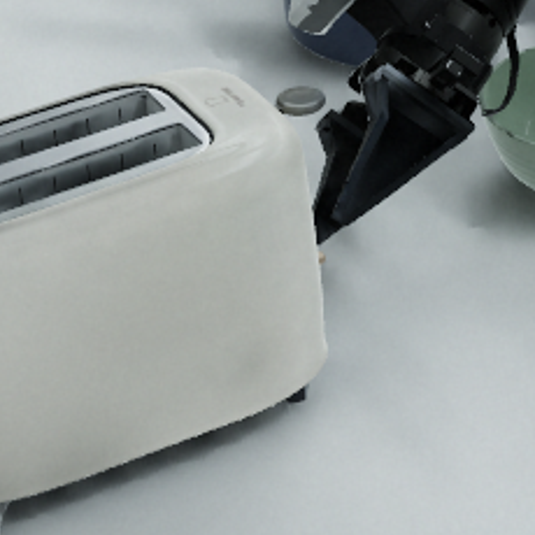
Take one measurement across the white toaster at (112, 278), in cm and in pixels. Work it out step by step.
Actual span ≈ 18.9 cm
Edge pixels: (19, 111), (199, 434)
Span in pixels = √((199 − 19)² + (434 − 111)²) = 370 px
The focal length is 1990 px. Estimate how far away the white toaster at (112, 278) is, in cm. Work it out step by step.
Depth = focal length × actual span / span in pixels = 1990 × 18.9 / 370 = 101.7 cm
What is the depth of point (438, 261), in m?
1.161
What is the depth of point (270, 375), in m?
1.028
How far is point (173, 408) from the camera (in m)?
1.010
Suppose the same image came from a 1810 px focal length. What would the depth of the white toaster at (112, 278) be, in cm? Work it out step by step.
Depth = focal length × actual span / span in pixels = 1810 × 18.9 / 370 = 92.5 cm
